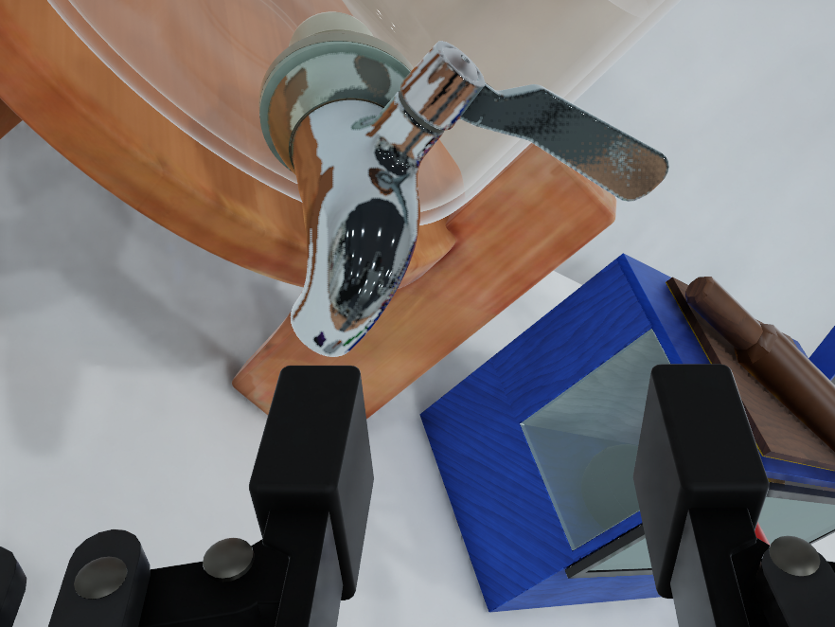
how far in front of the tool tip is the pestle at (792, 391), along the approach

about 17.5 cm

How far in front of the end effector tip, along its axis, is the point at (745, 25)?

about 40.3 cm

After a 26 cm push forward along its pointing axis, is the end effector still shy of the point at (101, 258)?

no

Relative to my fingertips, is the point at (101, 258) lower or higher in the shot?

higher

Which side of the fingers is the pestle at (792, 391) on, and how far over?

right: 11.7 cm

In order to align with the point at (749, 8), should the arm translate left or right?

right

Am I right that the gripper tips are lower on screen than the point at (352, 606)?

no

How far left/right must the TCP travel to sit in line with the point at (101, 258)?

left: 13.2 cm

